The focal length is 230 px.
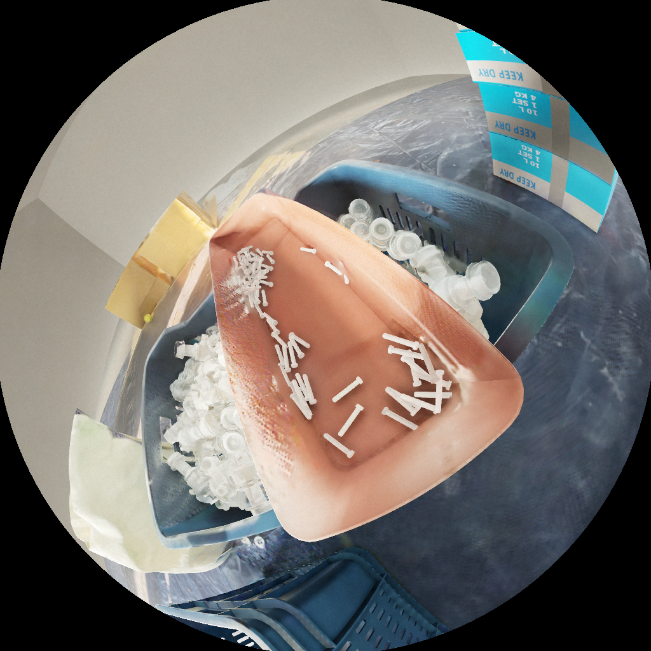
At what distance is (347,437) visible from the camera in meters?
0.141

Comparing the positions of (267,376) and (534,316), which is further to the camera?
(267,376)

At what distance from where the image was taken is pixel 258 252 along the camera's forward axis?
303mm

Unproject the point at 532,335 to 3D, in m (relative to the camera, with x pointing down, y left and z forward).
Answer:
(0.006, -0.111, 0.086)

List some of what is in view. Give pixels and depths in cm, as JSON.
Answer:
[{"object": "cardboard box", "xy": [194, 224], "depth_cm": 121.2}, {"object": "stacked blue cartons", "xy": [493, 130], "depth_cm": 31.1}]

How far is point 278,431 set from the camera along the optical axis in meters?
0.135

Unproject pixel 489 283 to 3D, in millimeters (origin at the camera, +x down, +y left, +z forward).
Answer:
(-33, -130, 146)

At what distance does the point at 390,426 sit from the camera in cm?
13.0

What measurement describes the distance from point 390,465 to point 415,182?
0.240 metres

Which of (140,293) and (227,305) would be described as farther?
(140,293)

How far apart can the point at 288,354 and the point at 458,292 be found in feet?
0.509

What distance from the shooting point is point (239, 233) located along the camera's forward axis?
13.62 inches

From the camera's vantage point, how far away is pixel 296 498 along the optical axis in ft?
0.332

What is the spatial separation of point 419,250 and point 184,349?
354mm

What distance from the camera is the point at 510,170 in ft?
1.209

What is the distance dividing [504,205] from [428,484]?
0.625 ft

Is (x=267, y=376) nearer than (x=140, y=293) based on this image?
Yes

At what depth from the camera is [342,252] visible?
0.181 meters
